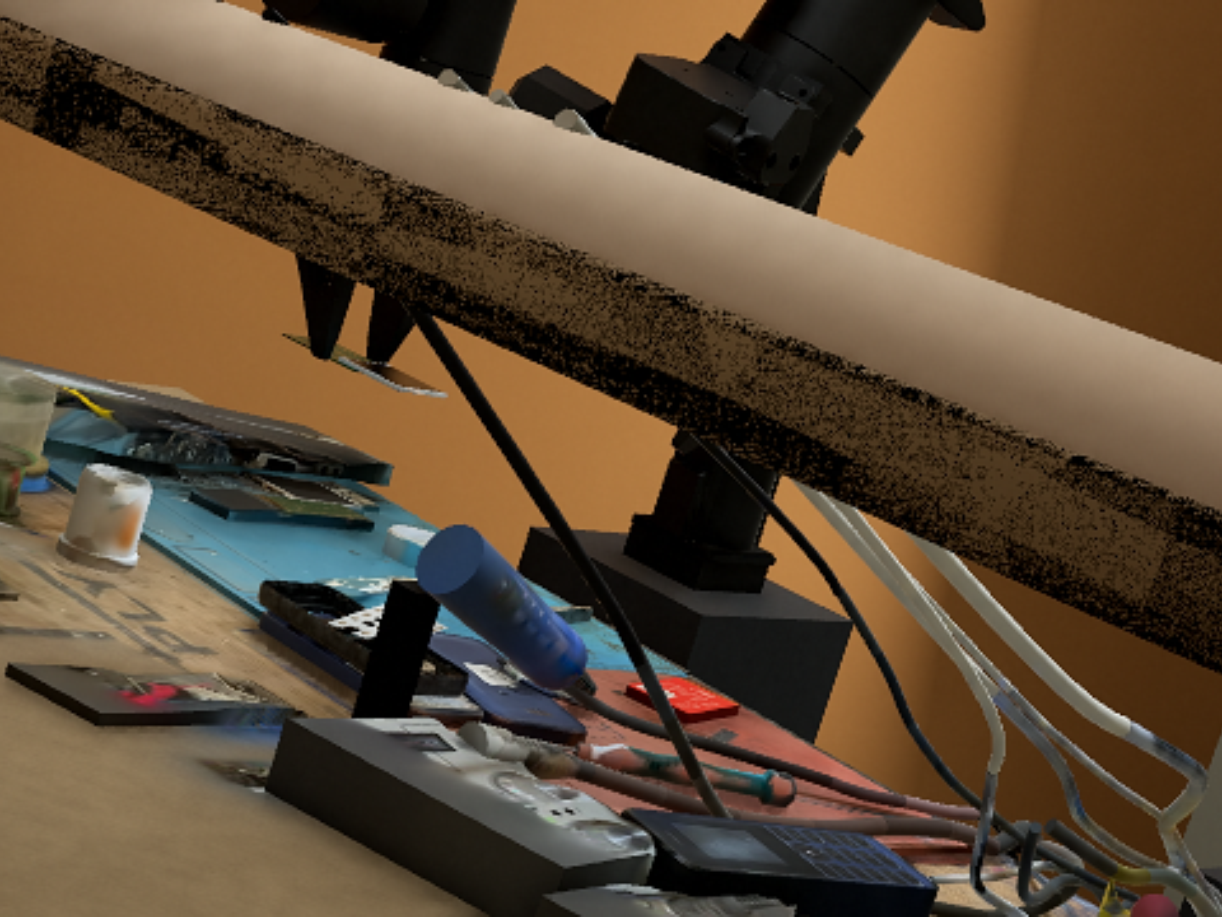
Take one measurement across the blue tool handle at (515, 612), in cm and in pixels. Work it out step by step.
True span ≈ 2.8 cm
Endpoints: (487, 641), (537, 592)
Span in pixels = √((537 − 487)² + (641 − 592)²) = 70 px
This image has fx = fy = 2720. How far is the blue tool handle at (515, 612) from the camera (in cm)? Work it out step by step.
Depth = focal length × true span / span in pixels = 2720 × 2.8 / 70 = 108.8 cm
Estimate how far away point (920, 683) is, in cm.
283.7
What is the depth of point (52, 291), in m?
1.923
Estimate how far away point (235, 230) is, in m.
2.016
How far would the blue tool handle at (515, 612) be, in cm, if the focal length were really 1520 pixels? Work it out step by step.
Depth = focal length × true span / span in pixels = 1520 × 2.8 / 70 = 60.8 cm
